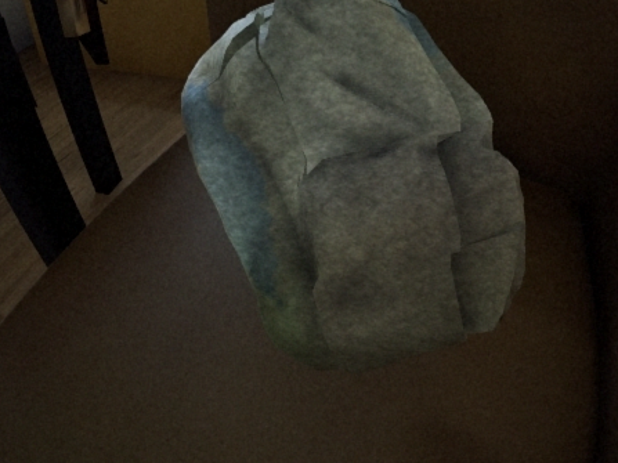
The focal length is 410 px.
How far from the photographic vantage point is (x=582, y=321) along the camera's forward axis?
0.972ft

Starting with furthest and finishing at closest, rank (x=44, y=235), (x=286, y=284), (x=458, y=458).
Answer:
(x=44, y=235)
(x=458, y=458)
(x=286, y=284)

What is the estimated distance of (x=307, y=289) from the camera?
0.486 ft

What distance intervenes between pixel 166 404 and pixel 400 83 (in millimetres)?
237

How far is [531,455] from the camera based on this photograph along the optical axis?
0.223 meters

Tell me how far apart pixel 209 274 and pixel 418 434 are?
198mm

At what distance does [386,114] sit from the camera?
0.128m

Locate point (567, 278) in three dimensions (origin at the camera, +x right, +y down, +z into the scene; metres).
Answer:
(0.236, 0.046, 0.327)

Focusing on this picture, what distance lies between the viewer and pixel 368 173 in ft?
0.427

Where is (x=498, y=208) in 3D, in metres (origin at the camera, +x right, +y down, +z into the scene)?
(0.074, -0.008, 0.150)

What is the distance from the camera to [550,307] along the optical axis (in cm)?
30.4

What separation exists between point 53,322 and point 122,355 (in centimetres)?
8.0

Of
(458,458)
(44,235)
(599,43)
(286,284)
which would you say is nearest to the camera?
(286,284)

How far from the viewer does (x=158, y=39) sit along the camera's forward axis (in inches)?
61.21

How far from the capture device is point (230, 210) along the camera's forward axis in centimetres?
15.0

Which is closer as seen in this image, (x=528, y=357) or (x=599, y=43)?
(x=528, y=357)

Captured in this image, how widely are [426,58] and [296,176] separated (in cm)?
6.4

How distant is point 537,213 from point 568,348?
16.0 centimetres

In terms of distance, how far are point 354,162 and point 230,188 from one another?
0.045m

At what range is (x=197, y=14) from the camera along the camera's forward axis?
149.8cm

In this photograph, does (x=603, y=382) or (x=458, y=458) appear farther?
(x=603, y=382)

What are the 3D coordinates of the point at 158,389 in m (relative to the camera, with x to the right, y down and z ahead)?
(-0.100, 0.109, 0.254)

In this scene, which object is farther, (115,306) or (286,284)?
(115,306)
